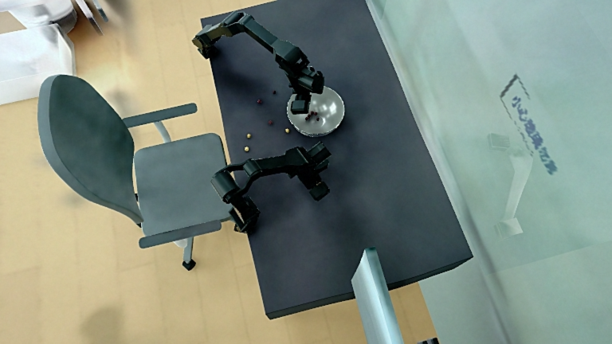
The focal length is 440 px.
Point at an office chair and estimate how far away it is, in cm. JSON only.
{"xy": [168, 193], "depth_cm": 195.3}
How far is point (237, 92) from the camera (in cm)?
172.2
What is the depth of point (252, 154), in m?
1.615
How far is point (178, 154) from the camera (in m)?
2.028
